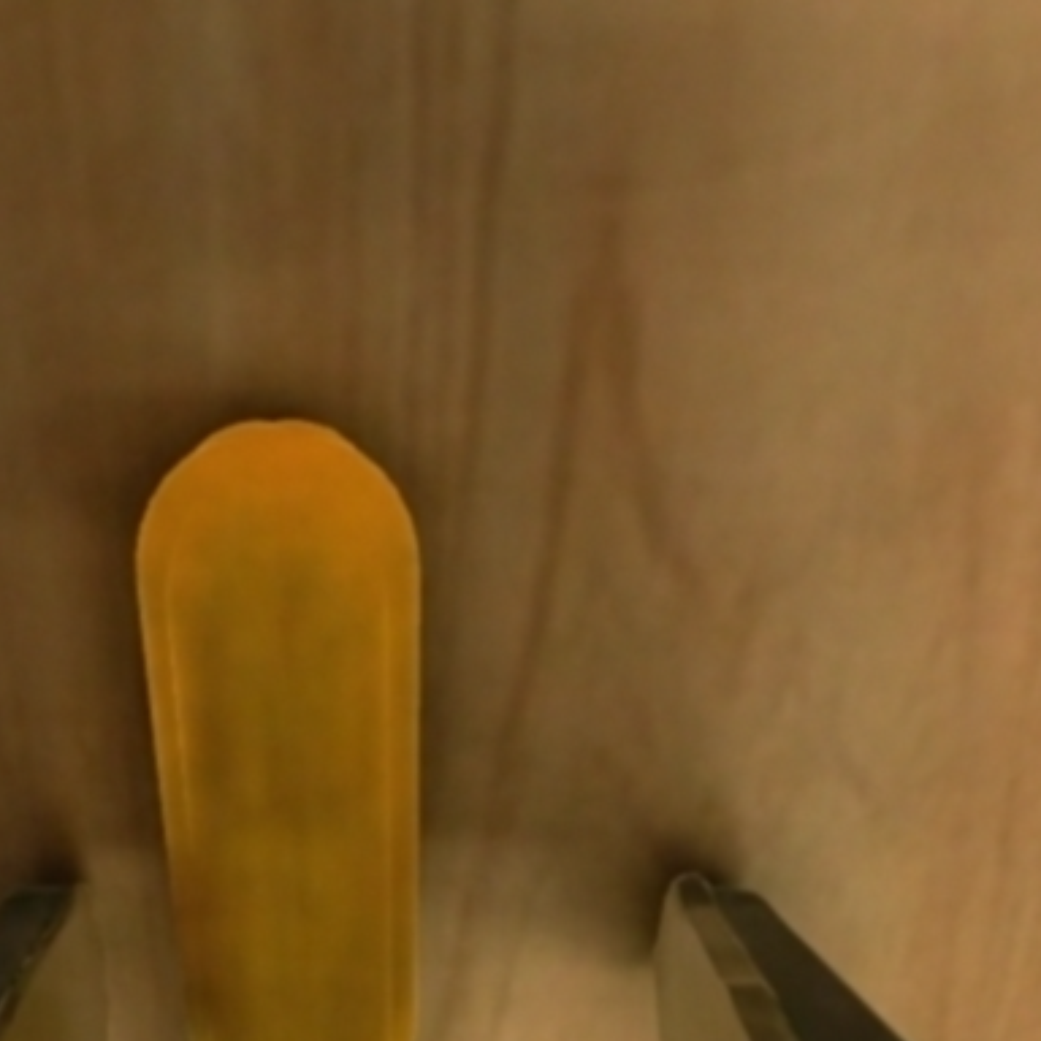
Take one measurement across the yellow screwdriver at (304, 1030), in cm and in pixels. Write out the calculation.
Physical size ≈ 1.6 cm
Edges: (189, 1037), (417, 1024)
Size in pixels = √((417 − 189)² + (1037 − 1024)²) = 228 px
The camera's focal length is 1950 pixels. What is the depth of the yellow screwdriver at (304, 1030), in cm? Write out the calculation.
Distance from the camera = focal length × physical size ÷ size in pixels = 1950 × 1.6 ÷ 228 = 13.7 cm
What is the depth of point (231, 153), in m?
0.107
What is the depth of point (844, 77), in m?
0.104
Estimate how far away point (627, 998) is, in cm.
15.6
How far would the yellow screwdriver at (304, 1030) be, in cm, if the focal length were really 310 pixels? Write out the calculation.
Distance from the camera = focal length × physical size ÷ size in pixels = 310 × 1.6 ÷ 228 = 2.2 cm
